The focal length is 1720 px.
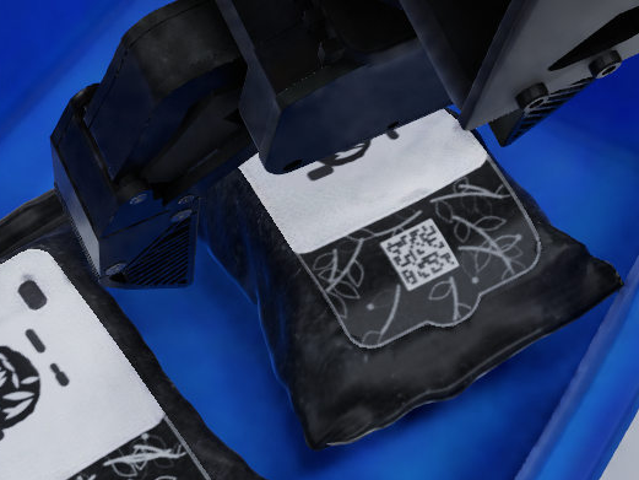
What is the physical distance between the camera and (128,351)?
1.389 feet

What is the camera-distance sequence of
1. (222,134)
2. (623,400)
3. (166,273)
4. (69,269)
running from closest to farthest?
(222,134) < (623,400) < (166,273) < (69,269)

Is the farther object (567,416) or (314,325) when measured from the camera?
(314,325)

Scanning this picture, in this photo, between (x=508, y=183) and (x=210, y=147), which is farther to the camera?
(x=508, y=183)

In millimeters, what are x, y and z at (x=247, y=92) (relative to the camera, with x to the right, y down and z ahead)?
(-13, -27, 310)

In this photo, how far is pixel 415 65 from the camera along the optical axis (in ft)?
0.996

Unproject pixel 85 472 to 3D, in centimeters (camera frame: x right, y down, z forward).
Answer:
(-5.5, 5.5, 40.4)

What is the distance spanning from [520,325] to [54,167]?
0.399 feet

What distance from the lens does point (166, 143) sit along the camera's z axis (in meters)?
0.338

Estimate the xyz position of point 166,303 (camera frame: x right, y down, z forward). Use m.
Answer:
(-0.042, 0.018, 0.474)

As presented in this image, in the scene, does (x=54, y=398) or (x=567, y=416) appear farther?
(x=54, y=398)

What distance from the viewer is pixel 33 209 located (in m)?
0.465

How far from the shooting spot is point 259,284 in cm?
44.2

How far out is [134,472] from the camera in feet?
1.323

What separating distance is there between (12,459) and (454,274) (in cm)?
11.6

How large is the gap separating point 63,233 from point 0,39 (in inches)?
3.19

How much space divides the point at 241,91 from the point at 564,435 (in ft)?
0.348

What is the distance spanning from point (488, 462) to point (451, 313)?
0.046 metres

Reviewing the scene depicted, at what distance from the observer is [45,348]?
0.424 m

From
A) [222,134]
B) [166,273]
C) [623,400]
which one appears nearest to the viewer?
[222,134]

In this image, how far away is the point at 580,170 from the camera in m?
0.502

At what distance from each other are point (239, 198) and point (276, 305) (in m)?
0.033

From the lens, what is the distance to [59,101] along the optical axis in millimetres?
522
